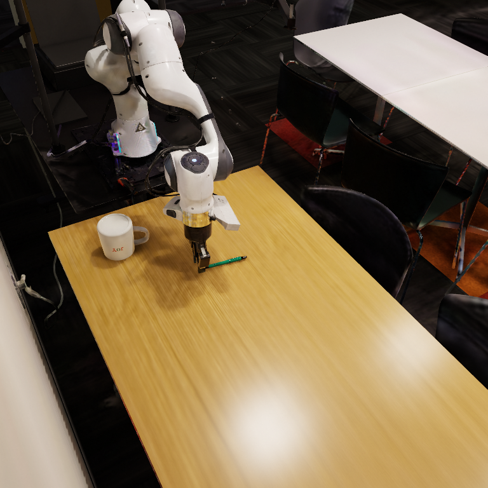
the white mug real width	0.4 ft.
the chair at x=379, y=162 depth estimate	6.7 ft.
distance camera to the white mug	4.8 ft.
